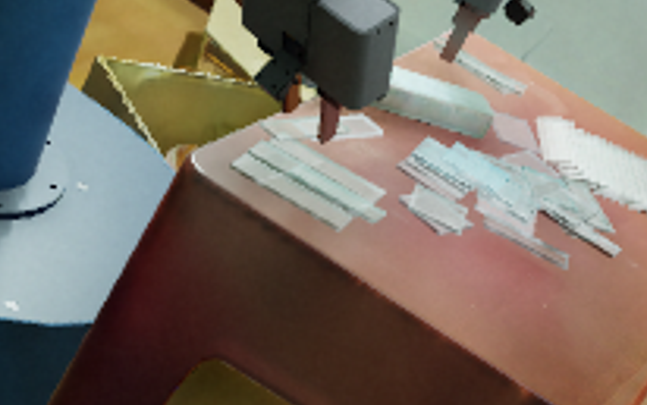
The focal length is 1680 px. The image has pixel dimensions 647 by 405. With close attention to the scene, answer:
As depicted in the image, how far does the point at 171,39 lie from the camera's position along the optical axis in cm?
283.5

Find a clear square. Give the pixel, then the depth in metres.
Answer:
(419,199), 1.393 metres

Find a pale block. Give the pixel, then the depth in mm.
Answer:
(413, 98), 1540 mm

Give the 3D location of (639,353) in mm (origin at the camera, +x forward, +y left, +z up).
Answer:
(1344, -251, -120)

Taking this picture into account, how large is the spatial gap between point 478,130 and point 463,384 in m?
0.397

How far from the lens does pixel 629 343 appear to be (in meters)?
1.351

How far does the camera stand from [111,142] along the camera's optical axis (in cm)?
184.7

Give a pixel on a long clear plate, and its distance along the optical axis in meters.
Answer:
[290,149], 1.380 meters

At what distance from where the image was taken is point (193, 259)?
1295 mm

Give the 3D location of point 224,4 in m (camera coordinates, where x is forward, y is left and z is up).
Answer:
(2.448, 0.144, 0.289)

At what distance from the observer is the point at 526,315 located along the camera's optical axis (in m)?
1.316

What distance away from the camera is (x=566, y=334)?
1.318 m

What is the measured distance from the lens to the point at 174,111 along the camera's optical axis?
2171mm

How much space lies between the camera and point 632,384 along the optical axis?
4.244ft
